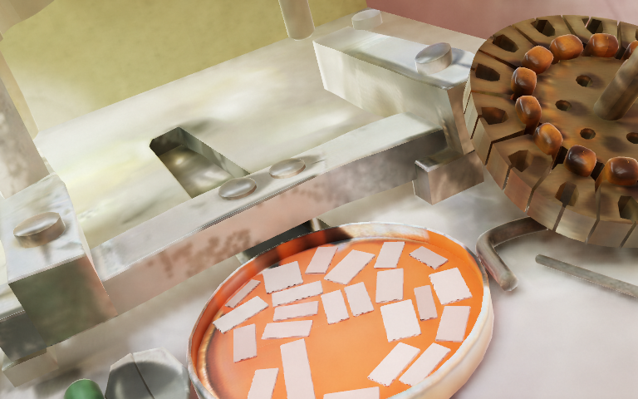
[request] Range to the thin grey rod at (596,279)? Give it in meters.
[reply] 0.243 m
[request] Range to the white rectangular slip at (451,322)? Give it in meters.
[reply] 0.238 m
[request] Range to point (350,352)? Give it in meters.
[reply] 0.240 m
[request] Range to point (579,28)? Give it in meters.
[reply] 0.309 m
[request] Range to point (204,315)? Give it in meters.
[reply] 0.270 m
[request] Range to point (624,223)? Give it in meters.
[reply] 0.239 m
